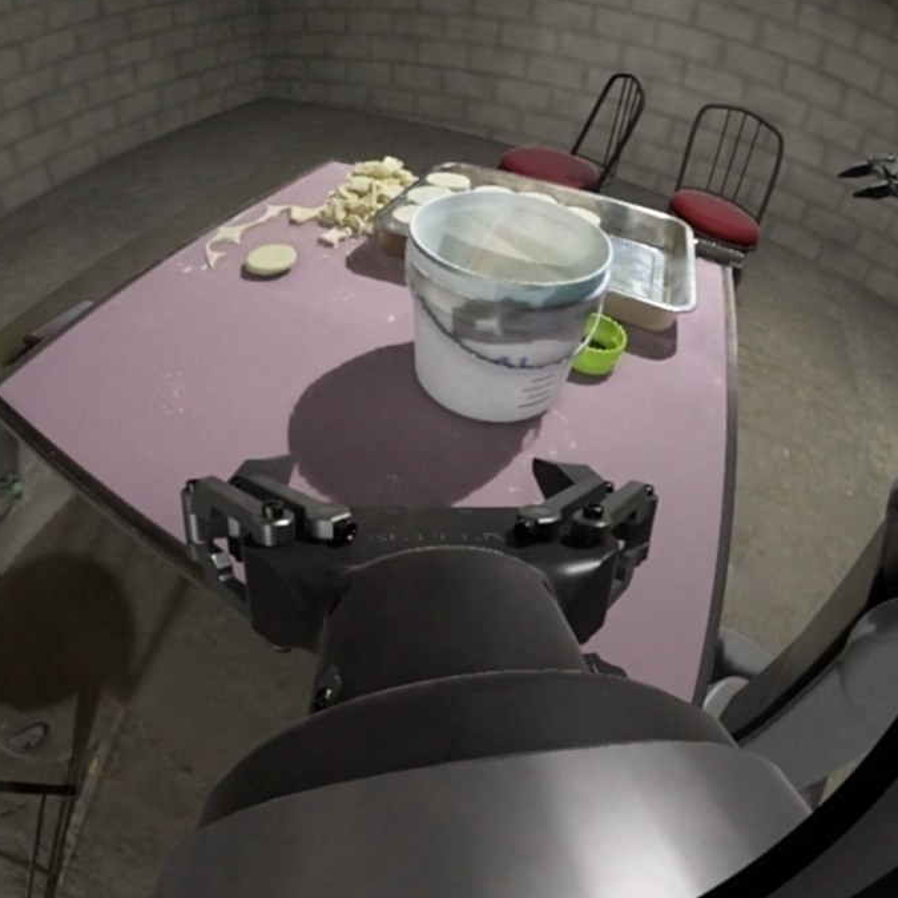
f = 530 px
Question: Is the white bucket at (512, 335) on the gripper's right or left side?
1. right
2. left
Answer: 1. right

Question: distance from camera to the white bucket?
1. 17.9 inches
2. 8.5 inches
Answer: 1. 17.9 inches

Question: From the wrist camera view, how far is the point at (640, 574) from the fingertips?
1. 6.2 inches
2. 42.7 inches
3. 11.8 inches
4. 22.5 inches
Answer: 3. 11.8 inches

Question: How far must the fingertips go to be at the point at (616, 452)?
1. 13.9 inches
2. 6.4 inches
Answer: 1. 13.9 inches

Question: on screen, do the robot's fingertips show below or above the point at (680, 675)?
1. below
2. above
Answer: 2. above

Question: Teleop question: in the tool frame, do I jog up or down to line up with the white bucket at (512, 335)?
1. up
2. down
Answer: 1. up

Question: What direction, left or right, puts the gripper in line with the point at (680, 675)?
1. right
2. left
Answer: 1. right

